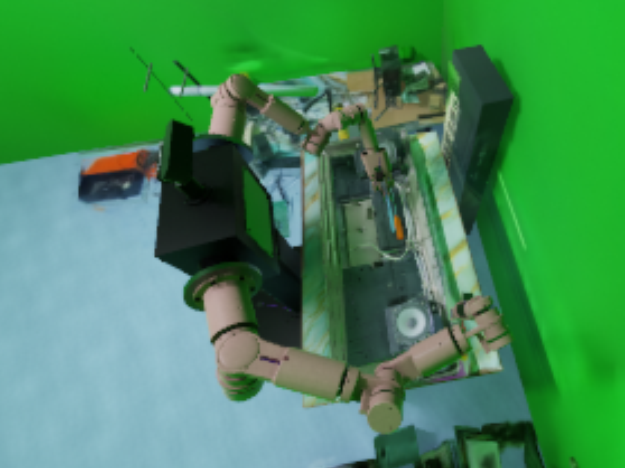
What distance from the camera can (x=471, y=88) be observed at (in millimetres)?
1083

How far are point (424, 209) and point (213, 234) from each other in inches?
27.67

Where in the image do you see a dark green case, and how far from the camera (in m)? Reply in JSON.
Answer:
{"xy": [404, 453], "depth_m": 1.478}

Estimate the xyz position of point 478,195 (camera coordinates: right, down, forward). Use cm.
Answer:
(81.8, -18.8, 155.4)

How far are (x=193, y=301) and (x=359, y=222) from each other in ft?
2.010

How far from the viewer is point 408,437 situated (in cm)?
149.5

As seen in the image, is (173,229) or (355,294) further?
(355,294)

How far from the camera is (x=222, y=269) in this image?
0.864 metres

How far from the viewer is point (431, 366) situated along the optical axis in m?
0.675

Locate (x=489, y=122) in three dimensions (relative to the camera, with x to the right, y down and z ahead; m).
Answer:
(0.634, -0.414, 1.099)

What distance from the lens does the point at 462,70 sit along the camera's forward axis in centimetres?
112.6

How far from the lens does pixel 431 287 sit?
1096 mm

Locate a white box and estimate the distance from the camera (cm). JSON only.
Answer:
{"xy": [487, 466], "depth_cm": 103.0}

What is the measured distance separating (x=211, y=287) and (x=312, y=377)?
0.329m

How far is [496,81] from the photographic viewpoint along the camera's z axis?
105.2 centimetres

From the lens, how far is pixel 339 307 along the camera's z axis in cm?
115.8

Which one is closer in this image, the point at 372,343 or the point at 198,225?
the point at 198,225

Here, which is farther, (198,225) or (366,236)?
(366,236)

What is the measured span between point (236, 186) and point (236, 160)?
0.095m
